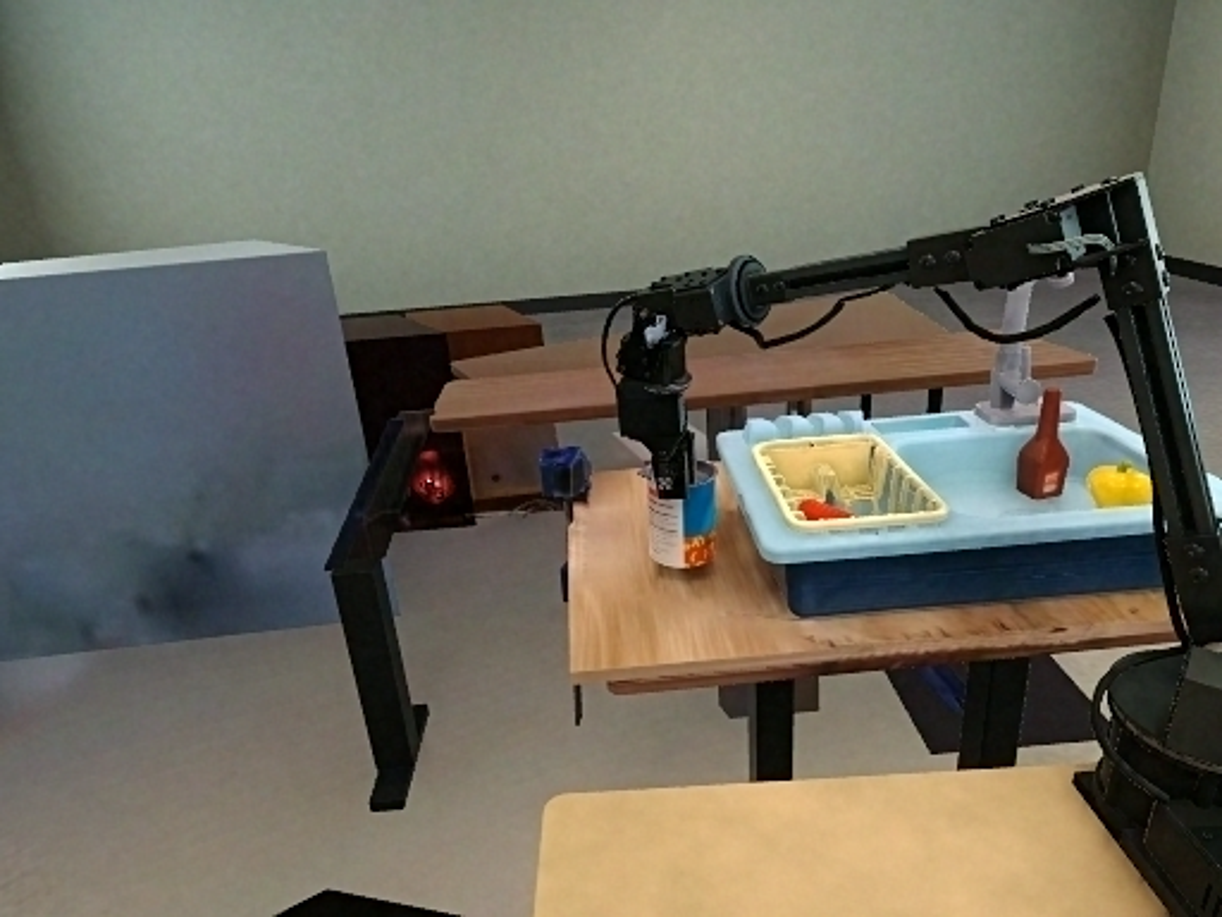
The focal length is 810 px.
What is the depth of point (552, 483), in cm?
86.1
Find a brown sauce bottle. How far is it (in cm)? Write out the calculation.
Position in the image: (1048, 464)
Endpoints: (1042, 404), (1042, 499)
Apparent span = 499 - 404 = 95 px
Real span ≈ 9.2 cm
Depth = focal length * real span / apparent span = 810 * 9.2 / 95 = 78.4 cm
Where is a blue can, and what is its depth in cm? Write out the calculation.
Position in the image: (693, 526)
Endpoints: (649, 522), (715, 522)
Apparent span = 715 - 649 = 66 px
Real span ≈ 5.9 cm
Depth = focal length * real span / apparent span = 810 * 5.9 / 66 = 72.4 cm
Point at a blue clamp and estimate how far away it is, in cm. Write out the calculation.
Position in the image: (564, 483)
Endpoints: (564, 449), (571, 522)
Apparent span = sqrt((571 - 564)^2 + (522 - 449)^2) = 73 px
Real span ≈ 8.0 cm
Depth = focal length * real span / apparent span = 810 * 8.0 / 73 = 88.8 cm
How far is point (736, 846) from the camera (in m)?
0.510
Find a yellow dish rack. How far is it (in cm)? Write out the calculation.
Position in the image: (781, 459)
Endpoints: (766, 488), (918, 476)
Apparent span = sqrt((918 - 766)^2 + (488 - 476)^2) = 152 px
Real span ≈ 13.4 cm
Depth = focal length * real span / apparent span = 810 * 13.4 / 152 = 71.4 cm
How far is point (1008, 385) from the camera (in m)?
0.805
